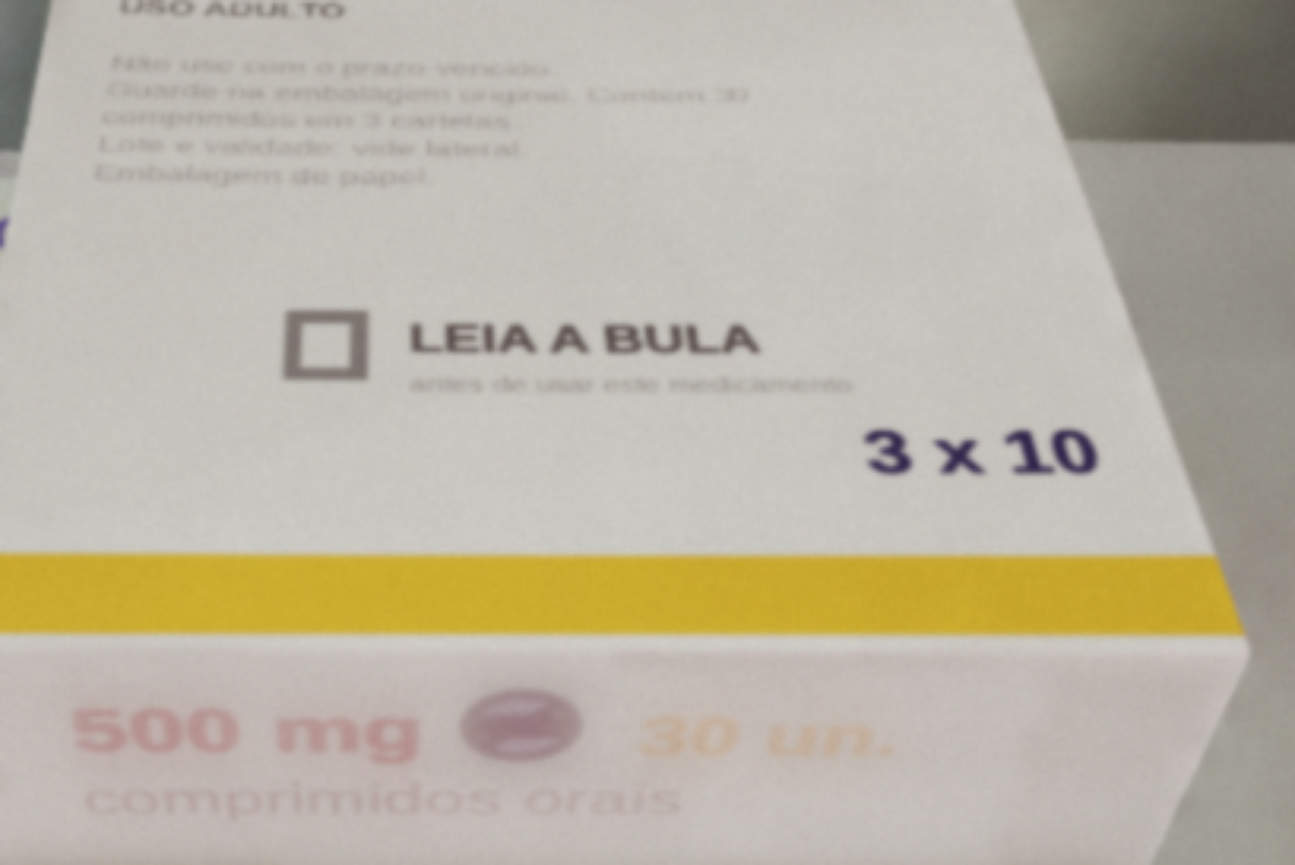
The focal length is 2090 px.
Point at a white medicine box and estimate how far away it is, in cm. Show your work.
Pixel: (530, 251)
Endpoints: (6, 232), (1098, 232)
Size in the image = 1098 - 6 = 1092 px
True size ≈ 6.9 cm
Depth = focal length · true size / size in the image = 2090 · 6.9 / 1092 = 13.2 cm
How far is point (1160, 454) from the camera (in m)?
0.119
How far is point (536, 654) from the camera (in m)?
0.109
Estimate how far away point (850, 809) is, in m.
0.120
